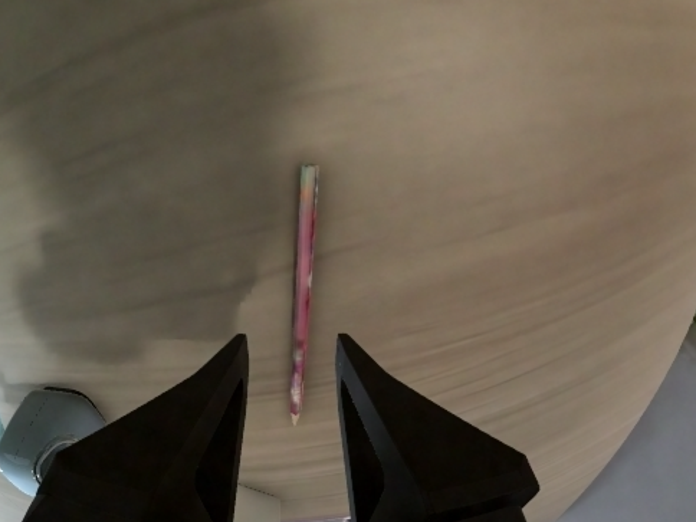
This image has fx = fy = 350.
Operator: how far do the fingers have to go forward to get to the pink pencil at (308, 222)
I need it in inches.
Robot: About 2.4in, forward only.
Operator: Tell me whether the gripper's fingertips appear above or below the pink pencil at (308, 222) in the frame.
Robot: In the frame, the gripper's fingertips are below the pink pencil at (308, 222).
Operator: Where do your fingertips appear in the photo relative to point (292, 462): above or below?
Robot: The fingertips appear above point (292, 462) in the photo.
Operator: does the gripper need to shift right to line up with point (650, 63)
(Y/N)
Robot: Y
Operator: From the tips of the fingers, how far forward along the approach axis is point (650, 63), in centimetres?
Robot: Approximately 7.1cm.
